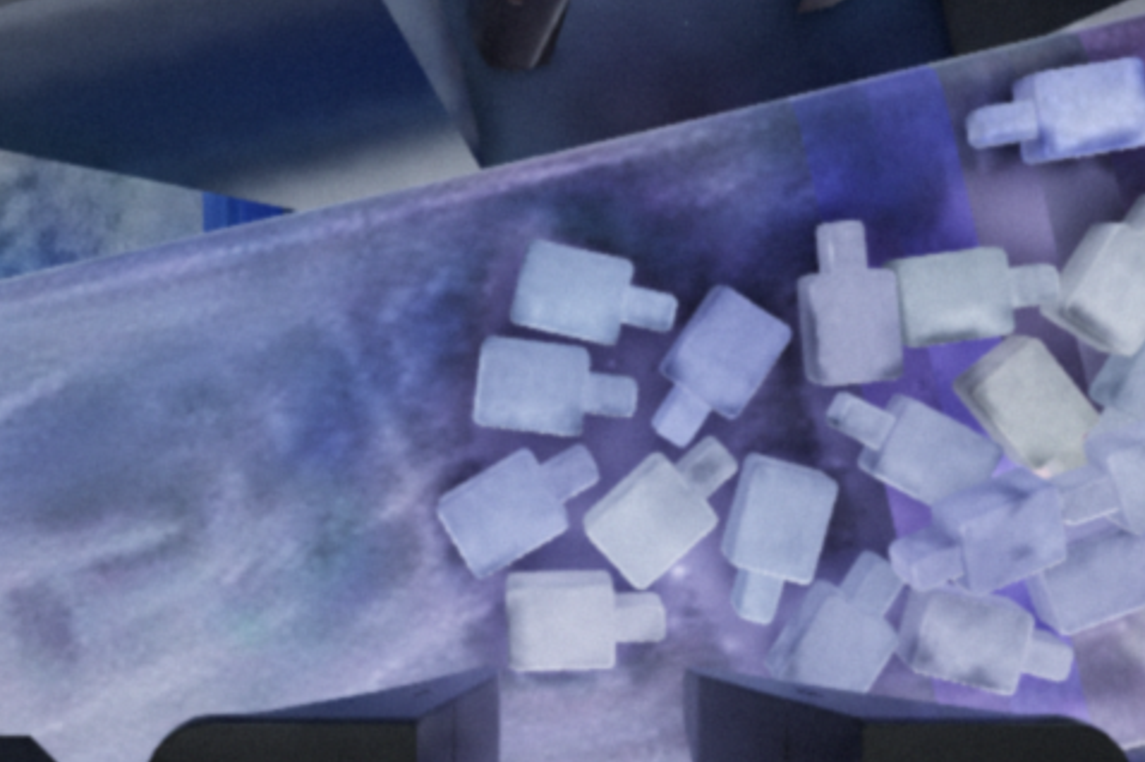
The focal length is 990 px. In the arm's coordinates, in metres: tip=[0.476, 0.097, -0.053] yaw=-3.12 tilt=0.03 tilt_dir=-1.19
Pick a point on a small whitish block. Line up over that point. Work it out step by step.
Small whitish block: pixel (650, 511)
Spot straight below the gripper: (585, 641)
Gap right in the picture ≈ 0.013 m
Gap up in the picture ≈ 0.027 m
Picture right, in the arm's axes = (cos(yaw), sin(yaw)) = (cos(-3.12), sin(-3.12)) = (-1.000, -0.022)
Picture up, in the arm's axes = (-sin(yaw), cos(yaw)) = (0.022, -1.000)
Move = gap right · picture right + gap up · picture up = 0.013 · (-1.000, -0.022) + 0.027 · (0.022, -1.000) = (-0.012, -0.027) m
New position = tip + move = (0.476, 0.097) + (-0.012, -0.027) = (0.464, 0.070) m
Distance to move = √((-0.012)² + (-0.027)²) = 0.030 m
Lined up to begin with (within 0.02 m)? 0.030 ≥ 0.02, so no
